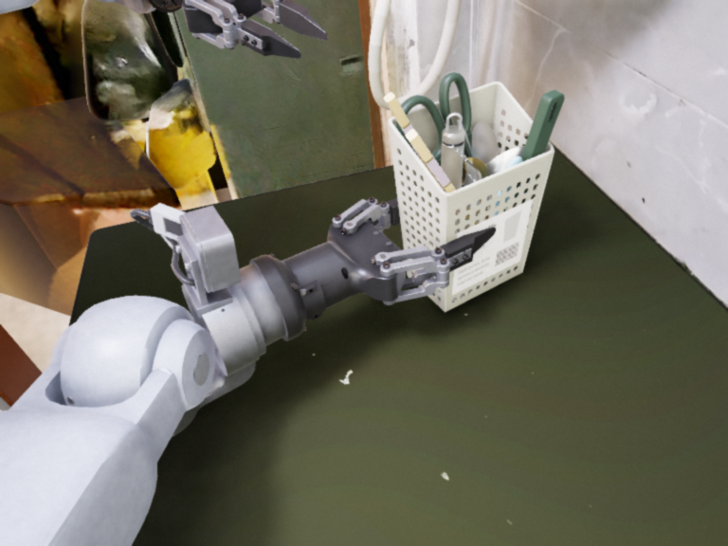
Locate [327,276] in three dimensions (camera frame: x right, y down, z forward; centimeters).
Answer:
(-2.8, 0.3, 40.3)

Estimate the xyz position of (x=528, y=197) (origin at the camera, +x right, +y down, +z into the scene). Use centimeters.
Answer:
(14.1, -6.5, 45.4)

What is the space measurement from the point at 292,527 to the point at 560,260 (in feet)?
1.156

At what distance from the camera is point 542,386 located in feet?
1.405

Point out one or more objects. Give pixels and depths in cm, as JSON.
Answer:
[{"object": "green handled kitchen knife", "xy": [544, 107], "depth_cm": 40.4}, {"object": "white hose", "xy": [383, 10], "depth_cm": 68.3}, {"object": "wooden chopstick", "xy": [397, 109], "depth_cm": 36.7}, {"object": "perforated utensil holder", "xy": [464, 281], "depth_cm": 47.8}]

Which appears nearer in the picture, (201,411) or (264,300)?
(264,300)

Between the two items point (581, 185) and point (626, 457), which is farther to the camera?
point (581, 185)

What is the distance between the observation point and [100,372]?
1.067 feet

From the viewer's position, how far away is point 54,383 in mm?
335

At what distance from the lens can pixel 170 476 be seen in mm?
405

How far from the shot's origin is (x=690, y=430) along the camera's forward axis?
38.8 cm

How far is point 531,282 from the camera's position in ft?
1.688

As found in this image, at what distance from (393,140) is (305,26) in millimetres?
162

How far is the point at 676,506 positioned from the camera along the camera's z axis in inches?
13.80

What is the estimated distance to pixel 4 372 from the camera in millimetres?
1164

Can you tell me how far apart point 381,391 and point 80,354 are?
22.6 cm

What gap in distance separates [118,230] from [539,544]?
0.565 metres

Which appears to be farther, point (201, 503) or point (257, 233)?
point (257, 233)
